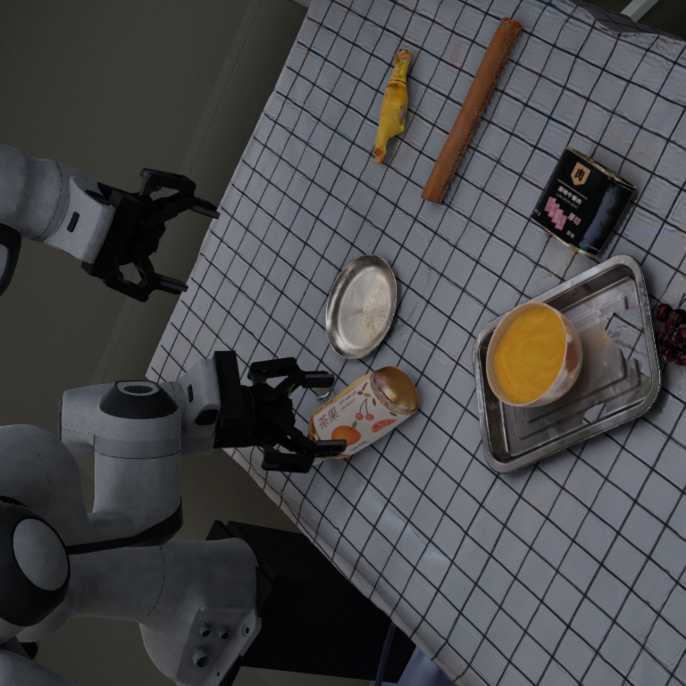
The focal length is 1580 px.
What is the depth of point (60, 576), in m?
1.38
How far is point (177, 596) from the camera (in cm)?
200.1
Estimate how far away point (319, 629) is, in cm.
213.2
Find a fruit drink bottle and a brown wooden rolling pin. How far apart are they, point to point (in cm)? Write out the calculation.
Fruit drink bottle: pixel (375, 400), depth ≈ 188.0 cm
Brown wooden rolling pin: pixel (485, 79), depth ≈ 190.6 cm
Gap in the image plane ≈ 40.9 cm
Depth gap = 190.6 − 188.0 = 2.6 cm
Total distance = √(gap in the image plane² + depth gap²) = √(40.9² + 2.6²) = 41.0 cm
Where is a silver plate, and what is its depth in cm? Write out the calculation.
Position in the image: (369, 293)
Edges: (348, 358), (374, 254)
Size in the image = √((374 − 348)² + (358 − 254)²) = 107 px
Actual size ≈ 13.8 cm
Depth = focal length × actual size / size in the image = 1580 × 13.8 / 107 = 203.8 cm
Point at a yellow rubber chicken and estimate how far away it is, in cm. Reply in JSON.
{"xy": [395, 113], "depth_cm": 202.5}
